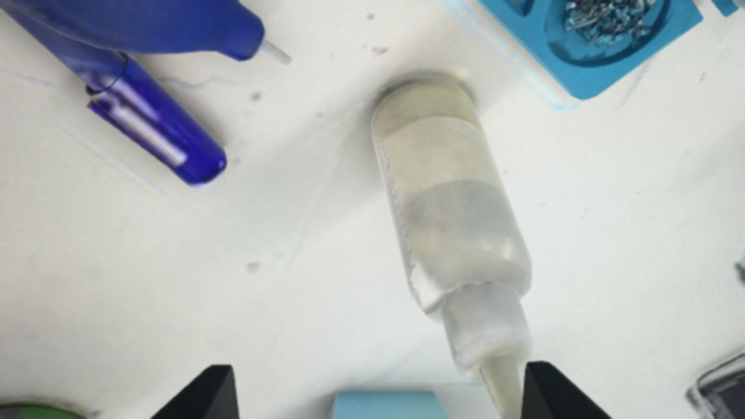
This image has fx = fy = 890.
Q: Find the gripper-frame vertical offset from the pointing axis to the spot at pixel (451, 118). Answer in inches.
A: In the gripper's frame, the vertical correction needed to align with the spot at pixel (451, 118) is 1.1 in down.
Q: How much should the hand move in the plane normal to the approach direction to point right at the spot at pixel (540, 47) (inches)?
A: The gripper should go 1.9 in right and 0.5 in down.
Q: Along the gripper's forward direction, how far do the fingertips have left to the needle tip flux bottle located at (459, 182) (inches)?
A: I'd say 5.0 in.
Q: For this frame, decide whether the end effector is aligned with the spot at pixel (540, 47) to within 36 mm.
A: no
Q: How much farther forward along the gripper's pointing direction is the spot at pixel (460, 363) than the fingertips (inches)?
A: About 3.4 in along the axis.
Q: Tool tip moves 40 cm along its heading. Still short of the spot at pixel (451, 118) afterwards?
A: no
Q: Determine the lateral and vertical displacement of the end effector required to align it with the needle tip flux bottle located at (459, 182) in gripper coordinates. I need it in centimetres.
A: Shift 2.2 cm right and 3.5 cm down.
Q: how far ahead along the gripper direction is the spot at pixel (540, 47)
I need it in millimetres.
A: 168 mm.
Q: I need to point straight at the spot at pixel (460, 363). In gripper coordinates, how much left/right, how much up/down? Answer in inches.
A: To center the spot at pixel (460, 363) on the tool axis, the gripper moves 0.8 in right and 2.5 in down.
